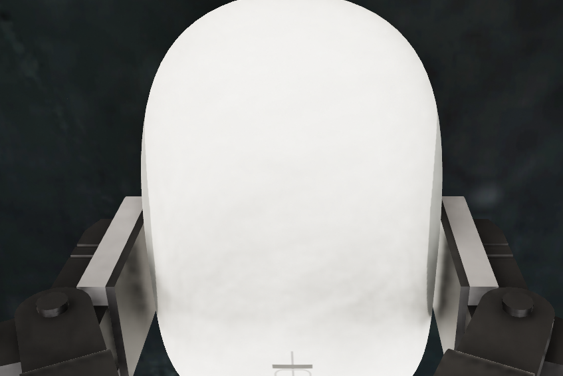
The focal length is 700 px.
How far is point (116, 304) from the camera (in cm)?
12.4
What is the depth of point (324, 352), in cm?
13.8
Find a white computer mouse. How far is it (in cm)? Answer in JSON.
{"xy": [292, 204], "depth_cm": 12.3}
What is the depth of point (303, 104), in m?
0.12
